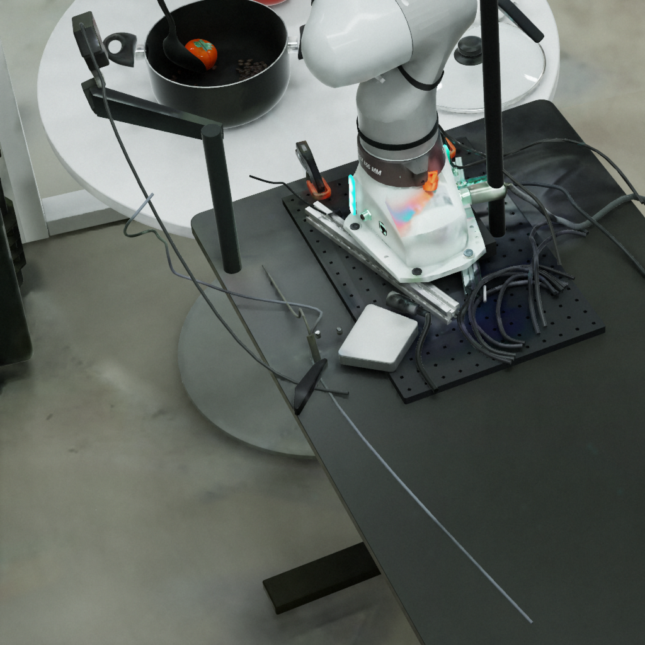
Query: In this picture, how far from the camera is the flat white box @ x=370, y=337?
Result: Approx. 2.89 m
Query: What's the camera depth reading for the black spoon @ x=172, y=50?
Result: Approx. 3.54 m
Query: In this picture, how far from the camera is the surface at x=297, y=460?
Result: Approx. 3.97 m
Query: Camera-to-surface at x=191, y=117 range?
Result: Approx. 2.90 m
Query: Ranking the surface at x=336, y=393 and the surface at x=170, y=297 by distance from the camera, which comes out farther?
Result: The surface at x=170, y=297
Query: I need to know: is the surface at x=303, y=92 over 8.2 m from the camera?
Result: No
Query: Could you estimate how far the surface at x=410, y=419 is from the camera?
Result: Approx. 2.82 m
